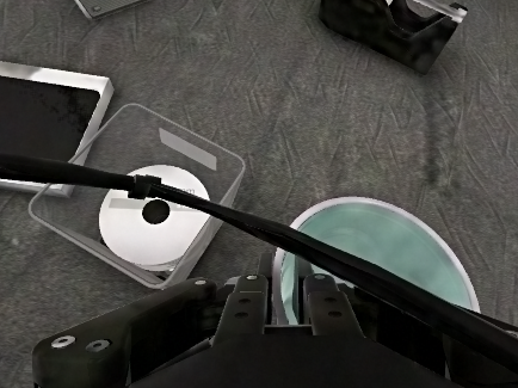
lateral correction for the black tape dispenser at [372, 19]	Right: 10.0 centimeters
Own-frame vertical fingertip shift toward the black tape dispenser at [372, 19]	Up
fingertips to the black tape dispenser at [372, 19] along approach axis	23.1 centimeters
